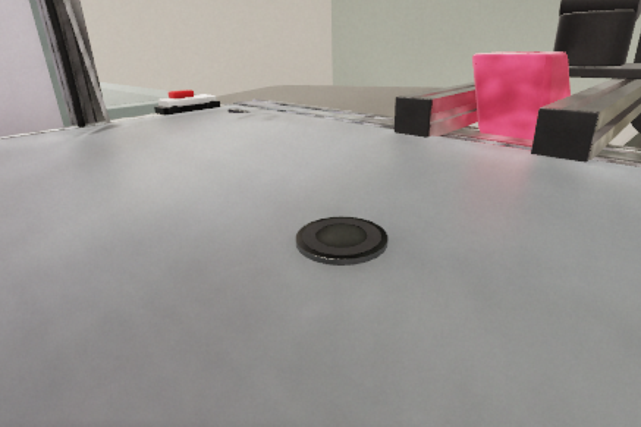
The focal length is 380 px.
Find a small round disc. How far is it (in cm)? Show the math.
Position in the image: (370, 241)
Endpoints: (296, 241), (386, 241)
Apparent size = 386 − 296 = 90 px
Real size ≈ 3.2 cm
Distance from the camera = focal length × real size ÷ apparent size = 380 × 3.2 ÷ 90 = 13.5 cm
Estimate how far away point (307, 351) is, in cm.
9.0
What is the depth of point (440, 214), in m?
0.158
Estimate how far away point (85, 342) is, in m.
0.095
